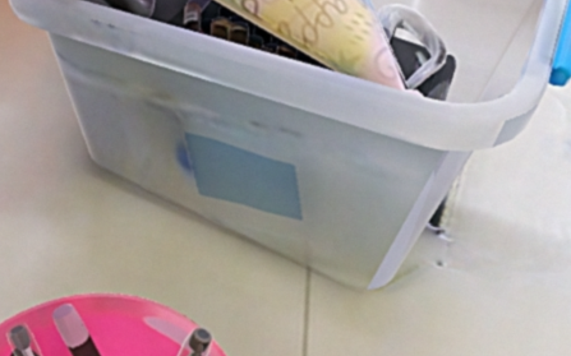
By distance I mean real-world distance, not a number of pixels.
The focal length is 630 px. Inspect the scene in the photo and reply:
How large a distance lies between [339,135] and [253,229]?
0.424ft

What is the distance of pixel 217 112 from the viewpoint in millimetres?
362

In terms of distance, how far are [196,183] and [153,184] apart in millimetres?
46

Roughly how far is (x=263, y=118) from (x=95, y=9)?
0.356 feet

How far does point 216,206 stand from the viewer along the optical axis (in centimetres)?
43.9

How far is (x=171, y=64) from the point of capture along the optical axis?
326 mm

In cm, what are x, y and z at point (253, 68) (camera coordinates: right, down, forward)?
(-1.6, -5.4, 30.6)

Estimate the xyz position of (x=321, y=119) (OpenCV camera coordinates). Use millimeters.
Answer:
(18, -31, 331)

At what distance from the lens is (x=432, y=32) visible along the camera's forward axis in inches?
16.68

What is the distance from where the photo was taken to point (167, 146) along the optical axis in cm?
41.2

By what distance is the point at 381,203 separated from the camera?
359 millimetres

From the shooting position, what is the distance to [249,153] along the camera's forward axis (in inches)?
14.88

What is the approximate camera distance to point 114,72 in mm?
376

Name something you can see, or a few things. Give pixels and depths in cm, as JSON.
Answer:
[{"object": "clear black pen", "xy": [28, 352], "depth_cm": 23.2}, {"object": "clear storage box", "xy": [147, 92], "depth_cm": 37.7}]
